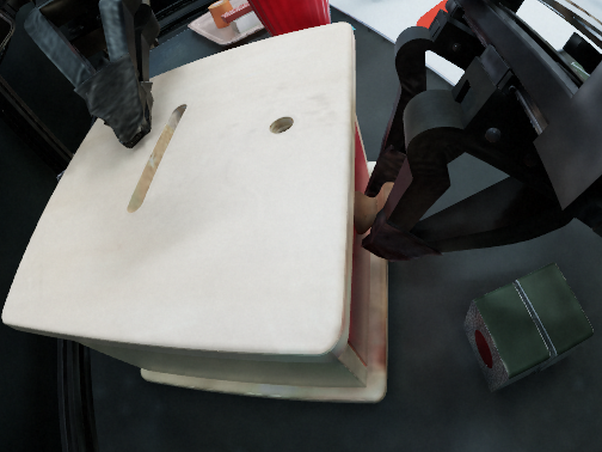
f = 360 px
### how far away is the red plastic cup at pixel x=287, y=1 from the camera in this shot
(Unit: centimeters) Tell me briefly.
Close to 30.2 cm.

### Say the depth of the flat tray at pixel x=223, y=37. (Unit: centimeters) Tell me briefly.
Depth: 46.9 cm.

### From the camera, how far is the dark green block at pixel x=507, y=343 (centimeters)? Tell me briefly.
It's roughly 11.7 cm from the lens.

